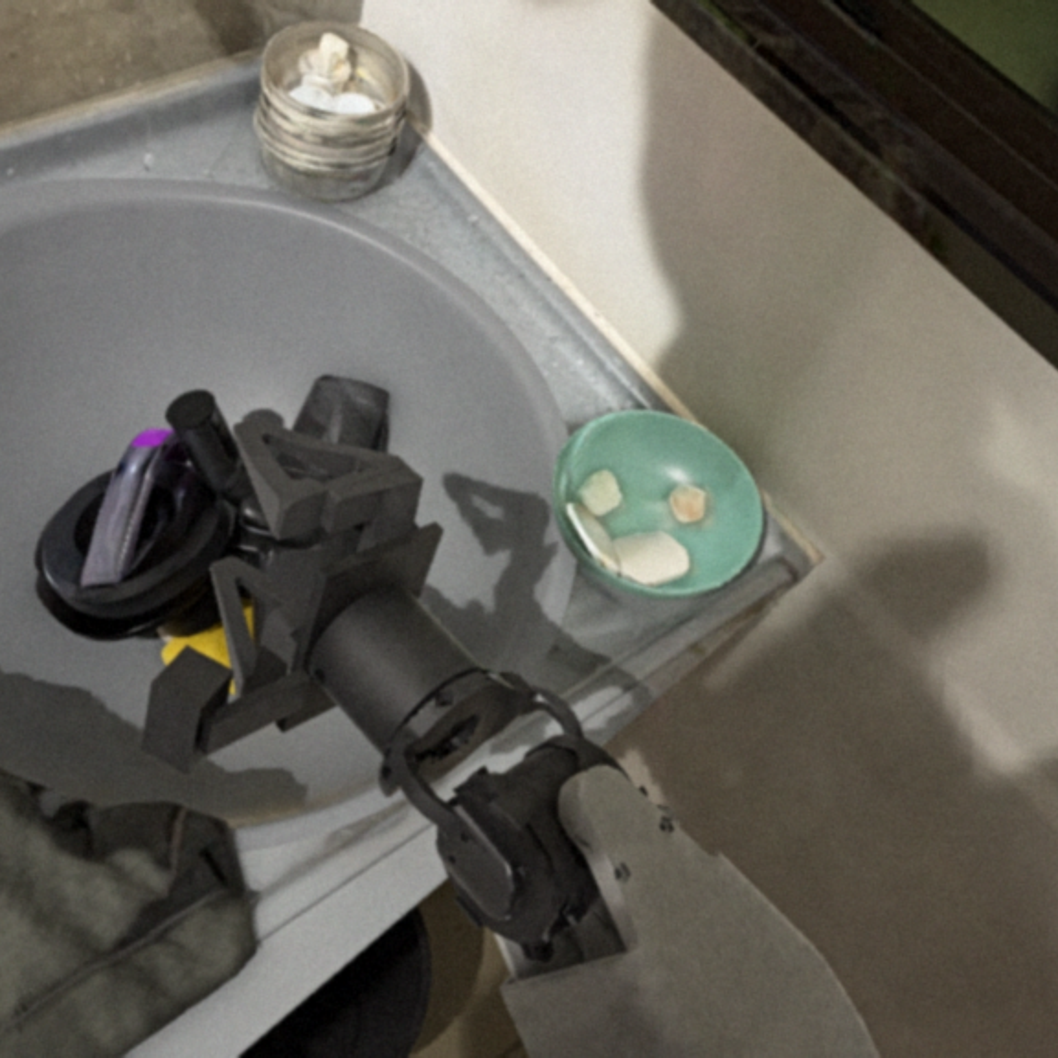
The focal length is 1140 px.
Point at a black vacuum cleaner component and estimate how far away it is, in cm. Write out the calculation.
Pixel: (158, 515)
Edges: (69, 629), (216, 492)
Apparent size = sqrt((216 - 69)^2 + (629 - 492)^2) = 201 px
Physical size: about 14.3 cm
Distance from the camera = focal length * physical size / apparent size = 1140 * 14.3 / 201 = 81.1 cm
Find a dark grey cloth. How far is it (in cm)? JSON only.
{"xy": [17, 921], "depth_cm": 55.9}
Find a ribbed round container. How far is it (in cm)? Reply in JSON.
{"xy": [280, 129], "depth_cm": 82.7}
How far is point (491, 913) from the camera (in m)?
0.432
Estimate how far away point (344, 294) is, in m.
0.906
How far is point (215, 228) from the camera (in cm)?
88.0
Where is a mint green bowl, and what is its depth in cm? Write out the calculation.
Pixel: (733, 515)
Edges: (551, 505), (761, 505)
Apparent size = 761 - 551 = 210 px
Physical size: about 13.8 cm
Distance from the camera = focal length * physical size / apparent size = 1140 * 13.8 / 210 = 74.9 cm
